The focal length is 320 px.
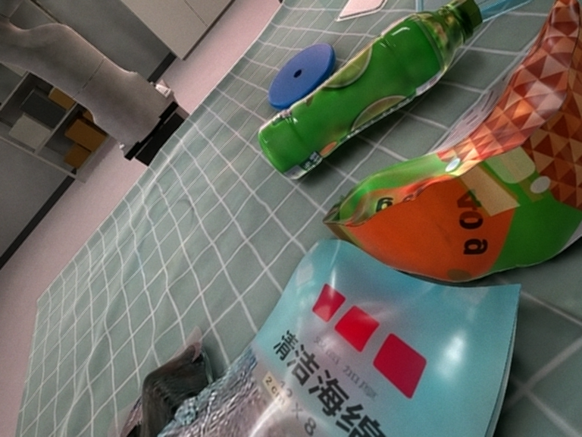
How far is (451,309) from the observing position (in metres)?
0.178

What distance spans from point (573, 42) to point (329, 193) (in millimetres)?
189

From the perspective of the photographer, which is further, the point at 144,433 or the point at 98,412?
the point at 98,412

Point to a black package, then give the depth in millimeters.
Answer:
(164, 383), 259 millimeters

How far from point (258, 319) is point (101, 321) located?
0.290 meters

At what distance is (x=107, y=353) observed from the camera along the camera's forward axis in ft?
1.324

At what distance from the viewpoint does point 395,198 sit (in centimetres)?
19.1

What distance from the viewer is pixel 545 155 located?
149mm

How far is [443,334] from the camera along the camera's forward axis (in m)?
0.174

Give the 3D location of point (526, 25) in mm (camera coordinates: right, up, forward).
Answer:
(194, 159, 260)

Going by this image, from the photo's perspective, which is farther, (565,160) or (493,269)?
(493,269)

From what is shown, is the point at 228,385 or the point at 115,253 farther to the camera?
the point at 115,253

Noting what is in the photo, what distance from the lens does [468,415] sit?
6.00 inches

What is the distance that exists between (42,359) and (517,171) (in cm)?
66.5

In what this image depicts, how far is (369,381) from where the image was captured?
0.596ft

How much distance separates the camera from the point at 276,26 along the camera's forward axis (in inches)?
22.69

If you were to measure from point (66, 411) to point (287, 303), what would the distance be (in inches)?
14.34

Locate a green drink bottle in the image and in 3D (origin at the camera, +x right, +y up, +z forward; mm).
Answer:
(399, 45), at (87, 138, 252)

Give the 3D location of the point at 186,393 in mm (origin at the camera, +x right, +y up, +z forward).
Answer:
(-83, -137, 248)
